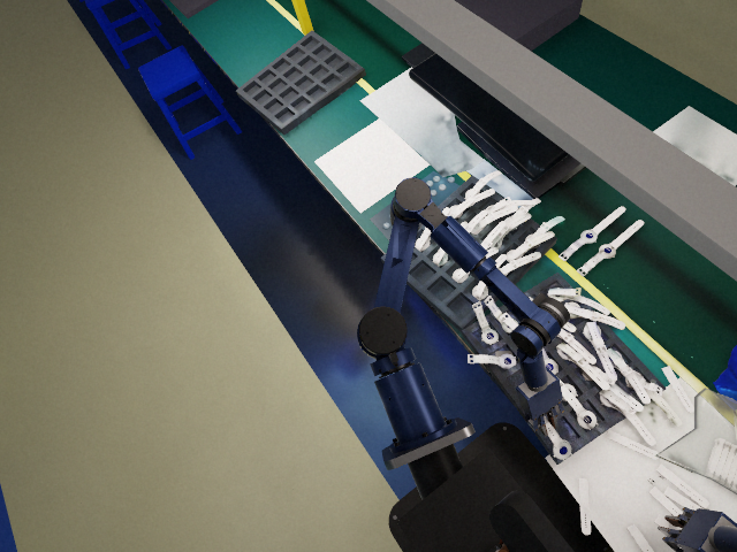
Is it the case that the point at <587, 28> lies farther from the camera than the point at <548, 386>?
Yes.
How far is the whitish sheet near <420, 129> from me, looking through this camera? Tell me briefly.
About 1.71 m.
So how far is the dark grey tray near <323, 71> from the whitish sheet near <420, 129>? Tell me briefly.
Somewhere around 0.52 m.
What's the length of the vector from the white paper near <356, 168> to the clear plastic bag near <731, 459>? Answer in a sentence.
The distance is about 1.33 m.
ok so the clear plastic bag near <731, 459> and the white paper near <356, 168>, which one is further away from the camera in this shot
Answer in a sentence.
That's the white paper.
